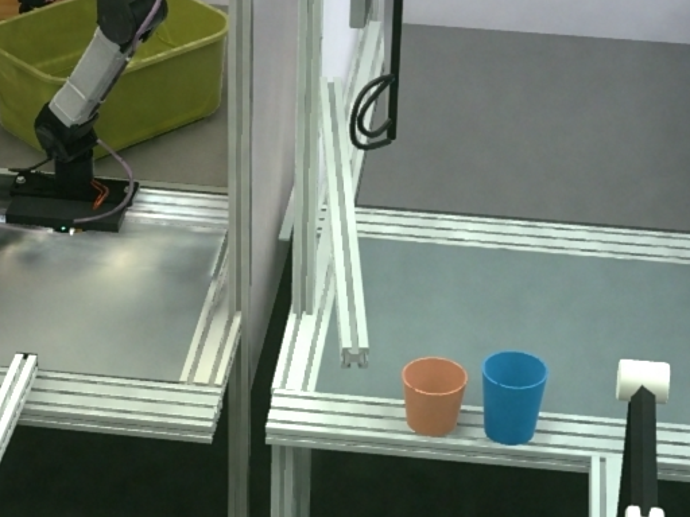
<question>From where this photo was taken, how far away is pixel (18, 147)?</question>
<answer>3.26 meters</answer>
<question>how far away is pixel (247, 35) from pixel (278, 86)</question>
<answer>0.36 meters</answer>
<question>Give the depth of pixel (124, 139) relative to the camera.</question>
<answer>3.22 meters</answer>
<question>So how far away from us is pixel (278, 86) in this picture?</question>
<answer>2.97 meters</answer>
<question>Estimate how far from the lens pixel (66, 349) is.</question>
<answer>2.76 meters</answer>
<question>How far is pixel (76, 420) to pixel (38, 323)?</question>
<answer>0.23 meters</answer>
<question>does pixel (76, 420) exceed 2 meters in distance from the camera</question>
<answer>yep</answer>
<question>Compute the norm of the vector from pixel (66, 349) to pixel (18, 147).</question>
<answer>0.61 meters</answer>
